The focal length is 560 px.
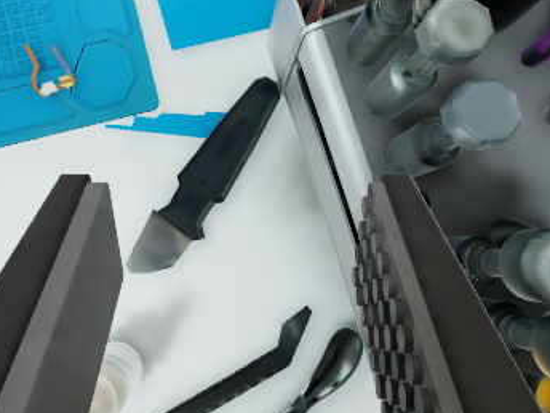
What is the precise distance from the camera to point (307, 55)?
21.7 centimetres

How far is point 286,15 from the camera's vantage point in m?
0.230

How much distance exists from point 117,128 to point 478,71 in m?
0.174

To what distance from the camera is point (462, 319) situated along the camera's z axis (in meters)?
0.063

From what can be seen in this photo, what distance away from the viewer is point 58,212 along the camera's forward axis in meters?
0.076

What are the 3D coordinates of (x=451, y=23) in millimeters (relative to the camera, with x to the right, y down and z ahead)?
(44, -46, 140)

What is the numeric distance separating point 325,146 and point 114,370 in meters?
0.126

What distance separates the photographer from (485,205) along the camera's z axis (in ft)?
0.682

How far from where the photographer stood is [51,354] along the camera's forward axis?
0.061m

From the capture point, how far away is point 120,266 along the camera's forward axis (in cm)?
9.3

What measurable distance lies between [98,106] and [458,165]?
180mm

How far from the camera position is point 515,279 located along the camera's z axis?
0.446 ft

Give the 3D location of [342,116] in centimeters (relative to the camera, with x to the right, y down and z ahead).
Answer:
(2.5, -3.4, 20.7)

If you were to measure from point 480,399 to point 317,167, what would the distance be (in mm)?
216

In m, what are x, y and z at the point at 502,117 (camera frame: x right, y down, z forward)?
(0.056, -0.022, 0.140)

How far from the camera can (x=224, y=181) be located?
0.927ft
